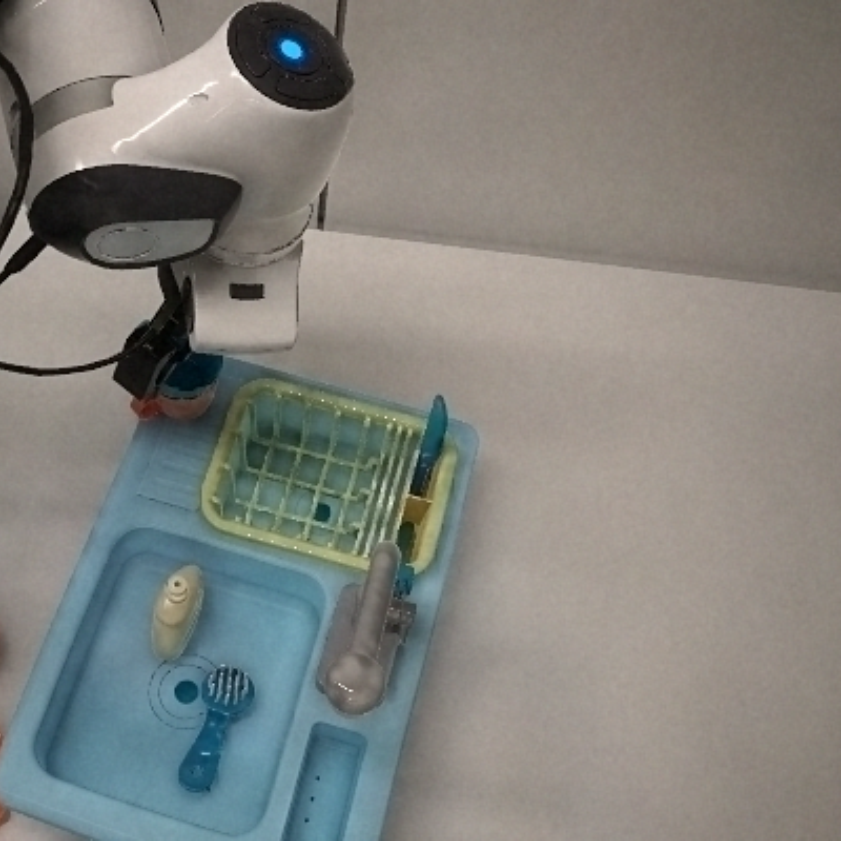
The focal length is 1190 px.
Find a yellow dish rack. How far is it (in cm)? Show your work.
Position in the image: (429, 507)
Endpoints: (214, 448), (445, 509)
Apparent span = √((445 - 214)² + (509 - 448)²) = 239 px
Physical span ≈ 18.5 cm
Depth = focal length · physical span / apparent span = 1190 · 18.5 / 239 = 92.1 cm
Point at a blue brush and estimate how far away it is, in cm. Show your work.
Position in the image: (228, 688)
Endpoints: (199, 792), (233, 668)
Apparent span = √((233 - 199)² + (792 - 668)²) = 129 px
Physical span ≈ 9.5 cm
Depth = focal length · physical span / apparent span = 1190 · 9.5 / 129 = 87.6 cm
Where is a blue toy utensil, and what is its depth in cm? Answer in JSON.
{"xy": [436, 425], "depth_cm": 93.8}
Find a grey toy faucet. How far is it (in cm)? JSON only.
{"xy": [371, 640], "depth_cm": 67.1}
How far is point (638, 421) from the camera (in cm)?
108.3
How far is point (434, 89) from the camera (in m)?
1.01
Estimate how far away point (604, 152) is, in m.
1.05
